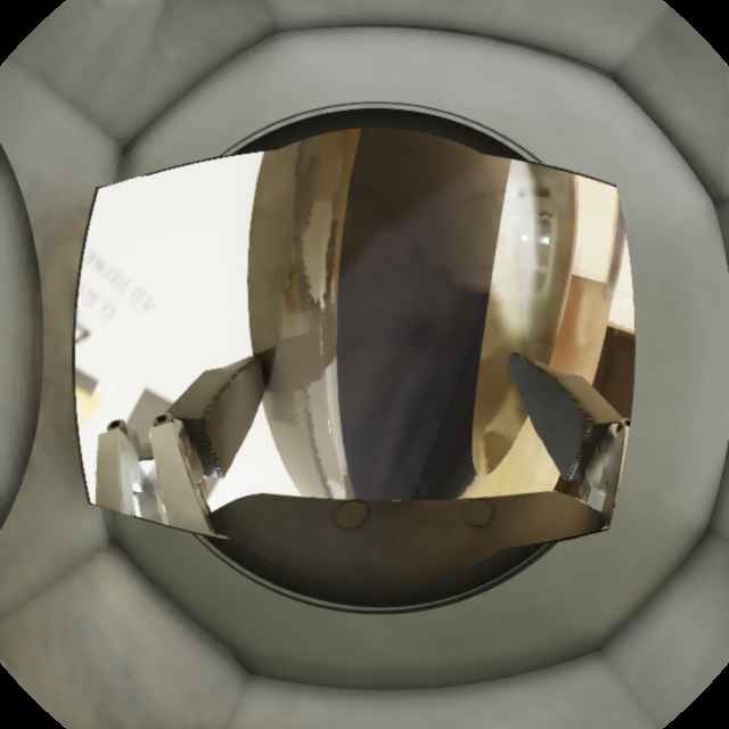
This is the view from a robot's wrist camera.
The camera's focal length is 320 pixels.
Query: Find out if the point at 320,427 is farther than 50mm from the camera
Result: Yep
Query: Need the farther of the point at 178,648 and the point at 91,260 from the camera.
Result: point at 91,260
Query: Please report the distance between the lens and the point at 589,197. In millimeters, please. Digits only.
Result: 488
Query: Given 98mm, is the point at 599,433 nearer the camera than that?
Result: Yep
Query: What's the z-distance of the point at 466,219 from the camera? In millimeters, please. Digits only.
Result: 111
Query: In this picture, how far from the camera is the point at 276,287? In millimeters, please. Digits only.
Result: 95
